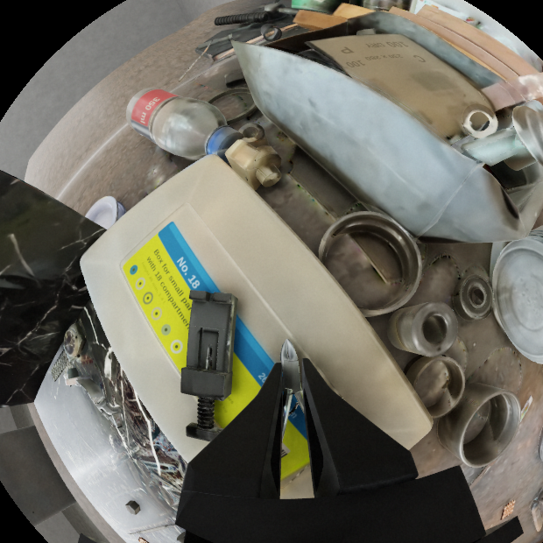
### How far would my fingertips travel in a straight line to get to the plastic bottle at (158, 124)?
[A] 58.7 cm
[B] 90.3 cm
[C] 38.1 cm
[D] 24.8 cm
[D] 24.8 cm

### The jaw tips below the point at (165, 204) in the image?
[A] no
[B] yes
[B] yes

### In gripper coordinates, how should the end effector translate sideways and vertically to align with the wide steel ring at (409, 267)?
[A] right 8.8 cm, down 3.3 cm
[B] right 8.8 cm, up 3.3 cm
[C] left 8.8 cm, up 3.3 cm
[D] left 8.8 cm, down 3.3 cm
[B] right 8.8 cm, up 3.3 cm

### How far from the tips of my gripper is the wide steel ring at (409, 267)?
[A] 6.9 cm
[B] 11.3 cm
[B] 11.3 cm

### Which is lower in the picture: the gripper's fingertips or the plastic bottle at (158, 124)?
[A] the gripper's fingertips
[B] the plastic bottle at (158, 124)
[A] the gripper's fingertips

